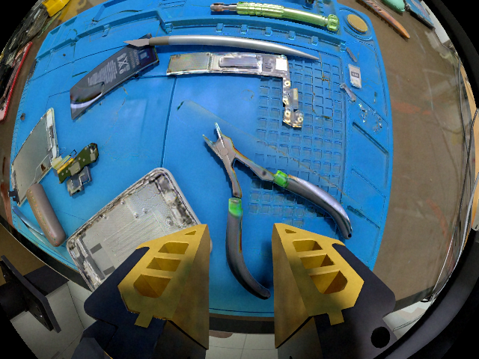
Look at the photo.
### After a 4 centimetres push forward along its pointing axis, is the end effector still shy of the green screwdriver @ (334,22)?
yes

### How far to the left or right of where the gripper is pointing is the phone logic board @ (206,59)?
2.3 centimetres to the left

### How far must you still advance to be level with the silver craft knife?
7.5 centimetres

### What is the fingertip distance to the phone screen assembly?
20.4 centimetres

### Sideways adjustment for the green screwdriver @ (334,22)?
7.6 centimetres to the right

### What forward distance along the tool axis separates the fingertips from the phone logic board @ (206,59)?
7.0 centimetres

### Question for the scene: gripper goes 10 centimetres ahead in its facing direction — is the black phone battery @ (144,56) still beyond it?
no

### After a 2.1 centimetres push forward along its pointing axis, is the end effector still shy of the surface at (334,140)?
yes

